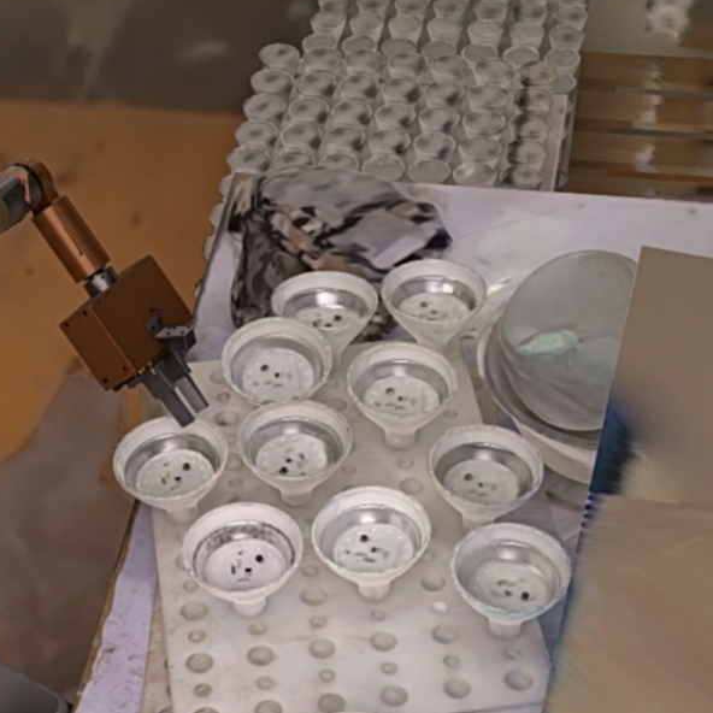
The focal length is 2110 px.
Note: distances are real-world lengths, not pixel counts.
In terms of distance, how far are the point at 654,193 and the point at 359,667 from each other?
6.492ft

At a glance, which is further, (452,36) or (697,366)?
(452,36)

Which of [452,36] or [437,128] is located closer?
[437,128]

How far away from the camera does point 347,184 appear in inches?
105.32

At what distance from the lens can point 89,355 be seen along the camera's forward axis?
211.5 cm

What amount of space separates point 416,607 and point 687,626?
1.695 feet

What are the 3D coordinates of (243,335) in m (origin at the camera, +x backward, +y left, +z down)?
(-2.294, 0.122, -0.023)

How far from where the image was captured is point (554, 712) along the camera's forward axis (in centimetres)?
157.8

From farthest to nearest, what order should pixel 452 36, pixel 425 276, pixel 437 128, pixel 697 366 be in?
pixel 452 36 > pixel 437 128 > pixel 425 276 > pixel 697 366

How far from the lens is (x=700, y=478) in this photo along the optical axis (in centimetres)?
176.2

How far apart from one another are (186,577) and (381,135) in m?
1.334

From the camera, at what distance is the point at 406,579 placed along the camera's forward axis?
2.143 meters

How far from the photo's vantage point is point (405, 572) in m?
2.151

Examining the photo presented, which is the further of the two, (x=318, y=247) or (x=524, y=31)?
(x=524, y=31)

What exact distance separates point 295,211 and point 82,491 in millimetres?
1007

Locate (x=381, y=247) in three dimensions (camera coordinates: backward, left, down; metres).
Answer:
(-2.581, -0.030, -0.133)

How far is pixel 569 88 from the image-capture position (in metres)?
3.760

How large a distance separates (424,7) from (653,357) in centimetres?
218.3

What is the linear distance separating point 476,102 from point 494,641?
4.886 ft

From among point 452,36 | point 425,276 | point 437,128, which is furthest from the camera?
point 452,36

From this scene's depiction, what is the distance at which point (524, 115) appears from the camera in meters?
3.370

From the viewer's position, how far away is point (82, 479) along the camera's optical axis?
343.7cm

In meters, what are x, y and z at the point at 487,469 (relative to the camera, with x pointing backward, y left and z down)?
(-2.180, -0.135, 0.116)
